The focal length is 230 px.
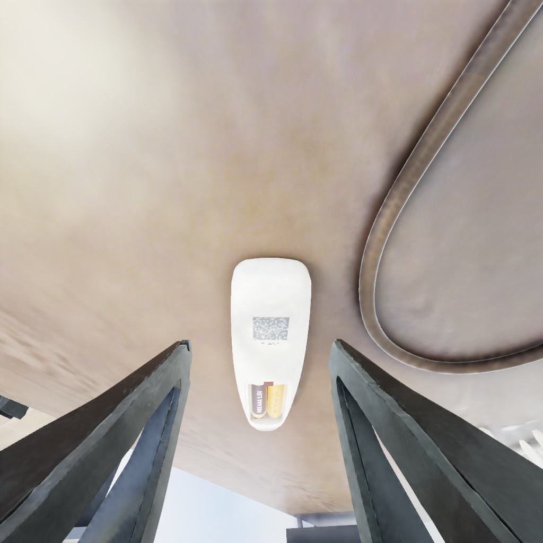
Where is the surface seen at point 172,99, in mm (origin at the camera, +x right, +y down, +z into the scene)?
(-32, -56, 74)

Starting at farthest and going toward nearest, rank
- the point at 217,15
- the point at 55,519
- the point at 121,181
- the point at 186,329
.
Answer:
the point at 186,329, the point at 121,181, the point at 217,15, the point at 55,519

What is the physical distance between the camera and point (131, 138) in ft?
0.261

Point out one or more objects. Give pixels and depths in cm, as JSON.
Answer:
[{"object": "yellow battery", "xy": [272, 396], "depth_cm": 14.2}, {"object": "small white remote control", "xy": [285, 311], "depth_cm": 9.9}, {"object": "dark brown cord", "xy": [375, 241], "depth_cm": 9.5}]

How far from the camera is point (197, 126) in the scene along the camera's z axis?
0.078m

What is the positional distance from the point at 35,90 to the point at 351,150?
105 mm

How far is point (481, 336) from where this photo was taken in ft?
0.461

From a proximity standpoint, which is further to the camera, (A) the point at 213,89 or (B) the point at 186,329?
(B) the point at 186,329

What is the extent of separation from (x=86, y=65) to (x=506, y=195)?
15.8 centimetres

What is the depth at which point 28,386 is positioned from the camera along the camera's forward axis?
0.157m

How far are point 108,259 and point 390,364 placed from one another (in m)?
0.176

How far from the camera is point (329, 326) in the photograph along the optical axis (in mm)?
132

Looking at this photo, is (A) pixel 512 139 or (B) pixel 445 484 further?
(A) pixel 512 139

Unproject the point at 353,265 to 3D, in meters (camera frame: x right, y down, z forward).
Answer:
(0.040, -0.003, 0.110)

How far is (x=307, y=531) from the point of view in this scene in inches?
13.04

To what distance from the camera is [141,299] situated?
118 millimetres

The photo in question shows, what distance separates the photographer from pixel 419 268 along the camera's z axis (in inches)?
4.41

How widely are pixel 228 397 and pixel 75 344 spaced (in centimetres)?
10.5
